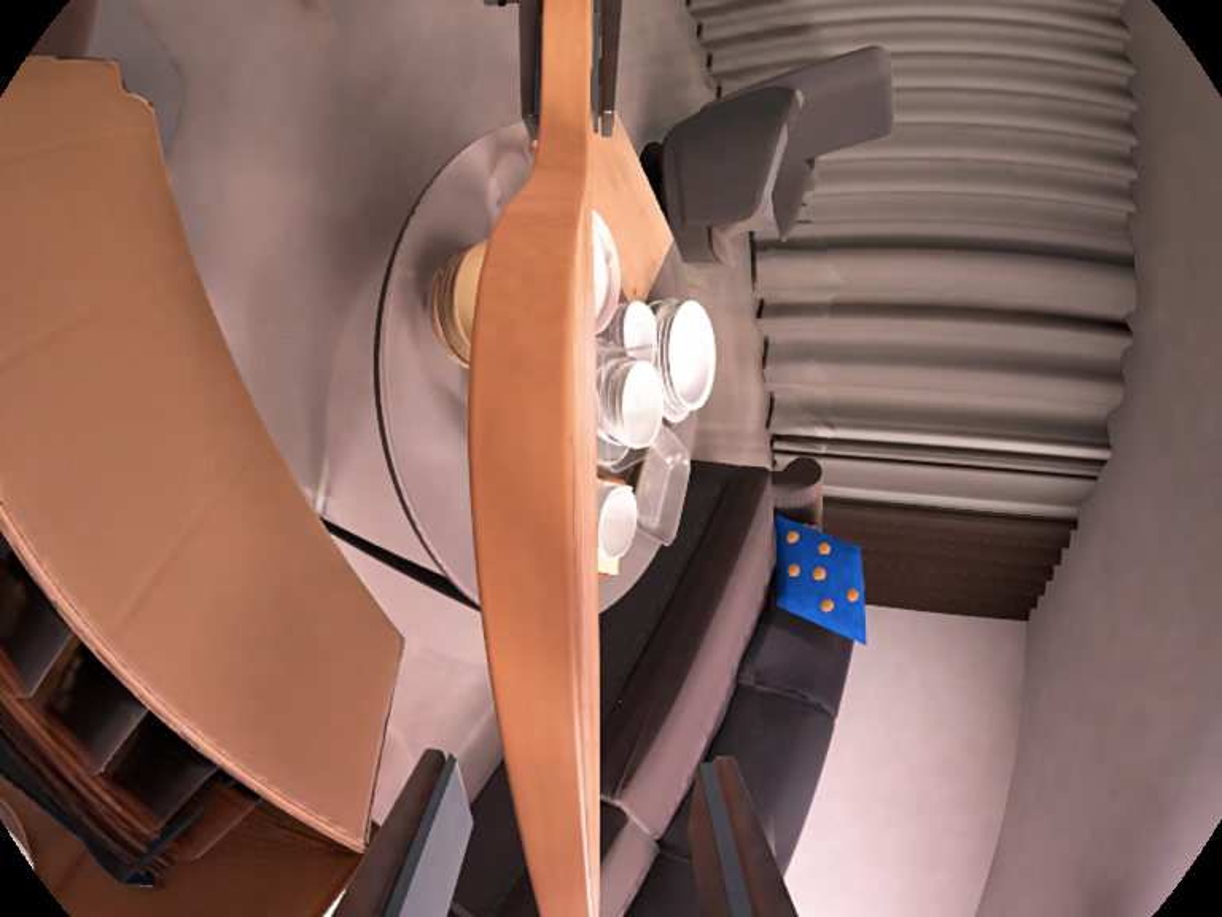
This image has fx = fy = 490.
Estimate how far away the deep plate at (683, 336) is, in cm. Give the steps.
Real size ~ 19.2 cm
Opposite edges: (690, 301), (690, 409)
Size in pixels = 409 - 301 = 108 px
Depth = focal length * real size / size in pixels = 490 * 19.2 / 108 = 87.1 cm
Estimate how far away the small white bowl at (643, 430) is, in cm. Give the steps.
Real size ~ 11.0 cm
Opposite edges: (640, 361), (640, 447)
Size in pixels = 447 - 361 = 86 px
Depth = focal length * real size / size in pixels = 490 * 11.0 / 86 = 62.7 cm
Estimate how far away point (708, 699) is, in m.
1.48
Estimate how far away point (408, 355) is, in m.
0.45
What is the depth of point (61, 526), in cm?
8.6
